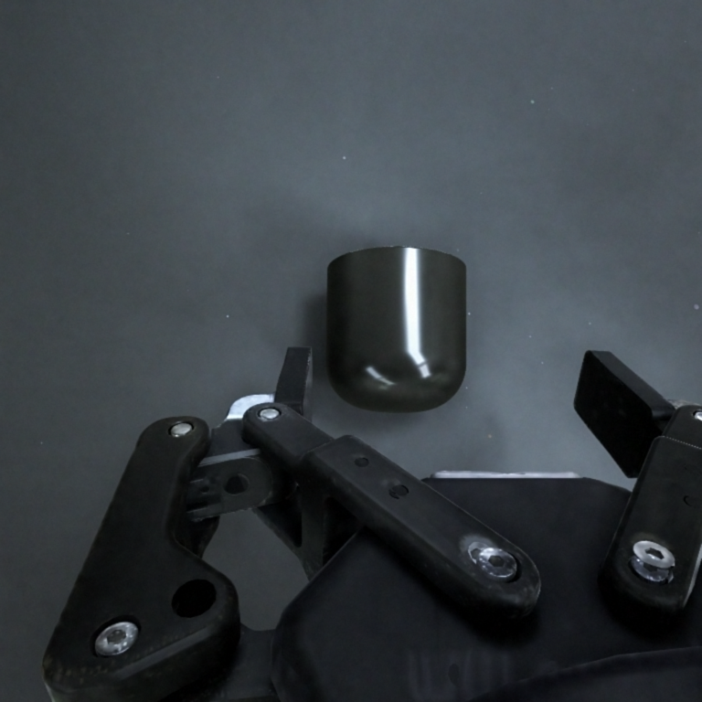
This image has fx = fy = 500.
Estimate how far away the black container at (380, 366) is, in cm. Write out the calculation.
True span: about 5.6 cm
Opposite edges: (395, 246), (395, 413)
Span in pixels = 413 - 246 = 167 px
Distance from the camera = focal length * true span / span in pixels = 500 * 5.6 / 167 = 16.8 cm
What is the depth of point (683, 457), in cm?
9.4
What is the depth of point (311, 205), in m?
0.22
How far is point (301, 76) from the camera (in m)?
0.23
